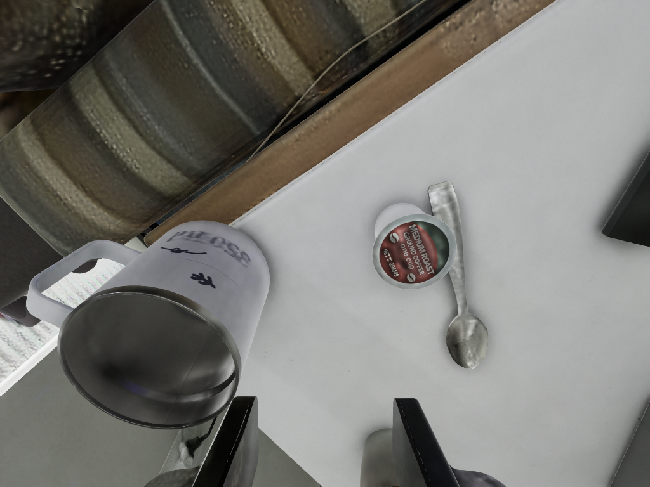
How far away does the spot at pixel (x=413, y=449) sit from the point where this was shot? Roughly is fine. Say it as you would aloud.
Eight centimetres
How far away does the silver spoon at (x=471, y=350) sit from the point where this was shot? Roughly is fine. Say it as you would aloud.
Twenty-eight centimetres
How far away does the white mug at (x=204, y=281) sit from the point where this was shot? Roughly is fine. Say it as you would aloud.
Seventeen centimetres
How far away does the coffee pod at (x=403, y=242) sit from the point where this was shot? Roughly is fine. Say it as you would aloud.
Twenty centimetres
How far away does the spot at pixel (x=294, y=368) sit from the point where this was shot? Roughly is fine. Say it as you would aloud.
Twenty-nine centimetres
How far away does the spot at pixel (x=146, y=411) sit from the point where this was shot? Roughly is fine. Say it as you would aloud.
Nineteen centimetres
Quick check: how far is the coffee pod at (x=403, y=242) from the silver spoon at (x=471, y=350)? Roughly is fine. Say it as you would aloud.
Fourteen centimetres
